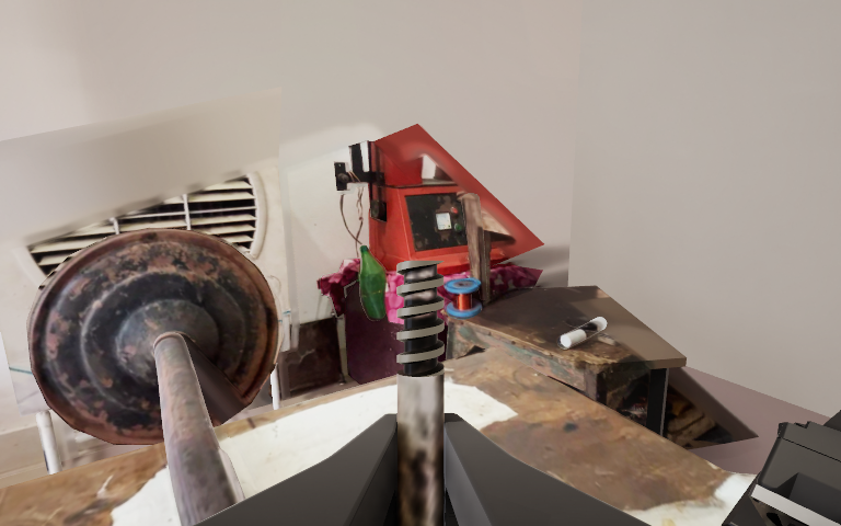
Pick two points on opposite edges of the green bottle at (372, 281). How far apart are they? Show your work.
Physical size ≈ 26.8 cm
Opposite edges: (372, 255), (372, 321)
Apparent size = 321 − 255 = 66 px
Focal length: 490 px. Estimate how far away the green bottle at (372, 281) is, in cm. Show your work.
Distance = focal length × physical size / apparent size = 490 × 26.8 / 66 = 199.0 cm
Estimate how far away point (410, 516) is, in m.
0.08
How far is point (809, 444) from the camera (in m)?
0.12
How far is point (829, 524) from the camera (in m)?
0.11
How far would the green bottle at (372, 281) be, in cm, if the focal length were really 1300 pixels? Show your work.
Distance = focal length × physical size / apparent size = 1300 × 26.8 / 66 = 527.9 cm
